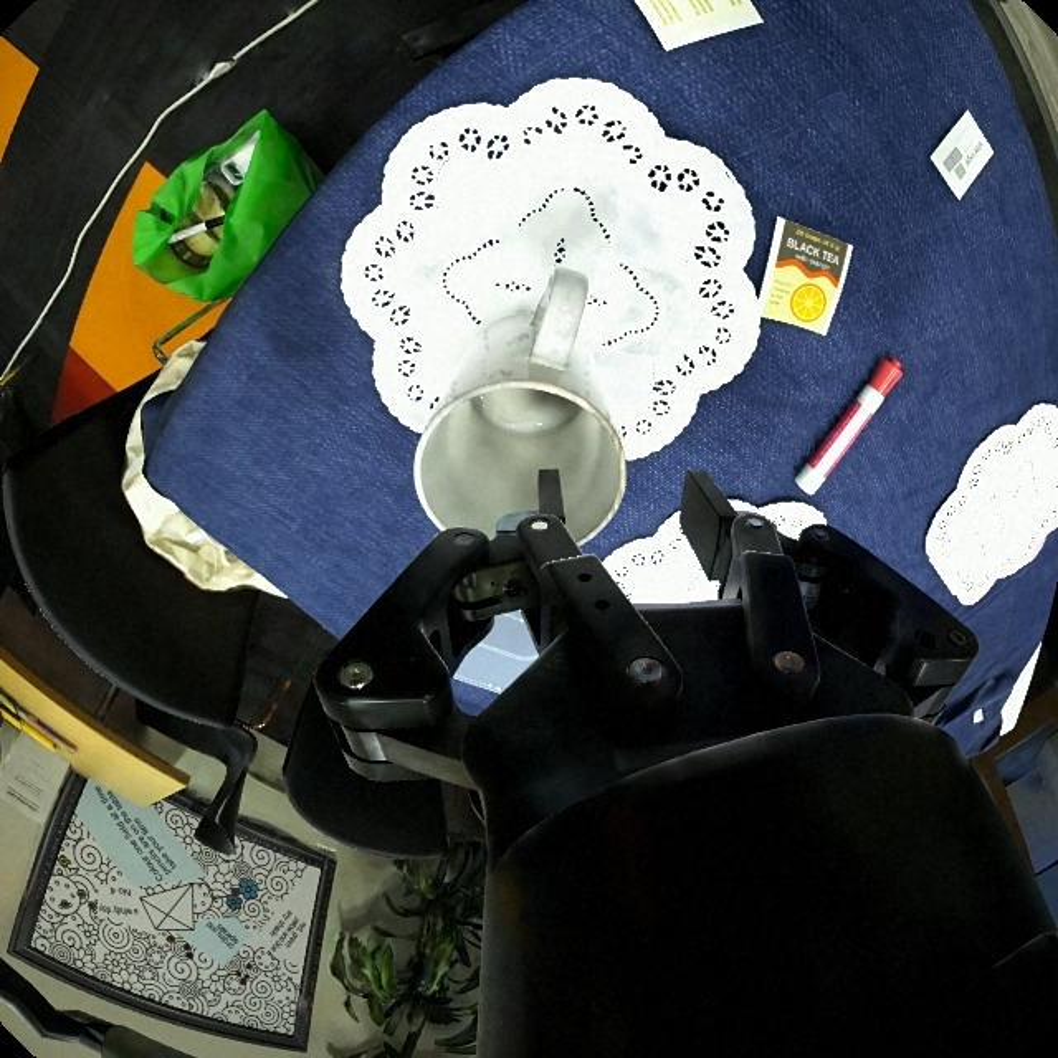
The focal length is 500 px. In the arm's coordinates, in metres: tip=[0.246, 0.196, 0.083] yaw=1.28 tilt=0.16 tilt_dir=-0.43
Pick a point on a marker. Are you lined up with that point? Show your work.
Marker: pixel (868, 397)
Where the gripper would land: (604, 423)
Gap right in the image ~ 0.200 m
Gap up in the image ~ -0.013 m (measured in the arm's xy plane; from this camera angle, the point appears above the landing spot)
Image right, in the arm's axes = (cos(yaw), sin(yaw)) = (cos(1.28), sin(1.28)) = (0.287, 0.958)
Image up, in the arm's axes = (-sin(yaw), cos(yaw)) = (-0.958, 0.287)
Move = gap right * image right + gap up * image up = 0.200 * (0.287, 0.958) + (-0.013) * (-0.958, 0.287) = (0.070, 0.188) m
Goal = tip + move = (0.246, 0.196) + (0.070, 0.188) = (0.316, 0.384) m
Distance to move = sqrt(0.070**2 + 0.188**2) = 0.201 m
Lined up (within 0.02 m)? 0.201 >= 0.02, so no
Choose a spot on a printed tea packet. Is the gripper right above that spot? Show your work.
Printed tea packet: pixel (805, 271)
Where the gripper would land: (604, 423)
Gap right in the image ~ 0.135 m
Gap up in the image ~ 0.064 m
Image right, in the arm's axes = (cos(yaw), sin(yaw)) = (cos(1.28), sin(1.28)) = (0.287, 0.958)
Image up, in the arm's axes = (-sin(yaw), cos(yaw)) = (-0.958, 0.287)
Move = gap right * image right + gap up * image up = 0.135 * (0.287, 0.958) + 0.064 * (-0.958, 0.287) = (-0.023, 0.148) m
Goal = tip + move = (0.246, 0.196) + (-0.023, 0.148) = (0.223, 0.344) m
Distance to move = sqrt((-0.023)**2 + 0.148**2) = 0.150 m
Lined up (within 0.02 m)? 0.150 >= 0.02, so no
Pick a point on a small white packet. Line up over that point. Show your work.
Small white packet: pixel (959, 171)
Where the gripper would land: (604, 423)
Gap right in the image ~ 0.252 m
Gap up in the image ~ 0.164 m
Image right, in the arm's axes = (cos(yaw), sin(yaw)) = (cos(1.28), sin(1.28)) = (0.287, 0.958)
Image up, in the arm's axes = (-sin(yaw), cos(yaw)) = (-0.958, 0.287)
Move = gap right * image right + gap up * image up = 0.252 * (0.287, 0.958) + 0.164 * (-0.958, 0.287) = (-0.085, 0.288) m
Goal = tip + move = (0.246, 0.196) + (-0.085, 0.288) = (0.161, 0.484) m
Distance to move = sqrt((-0.085)**2 + 0.288**2) = 0.300 m
Already lined up (within 0.02 m)? 0.300 >= 0.02, so no
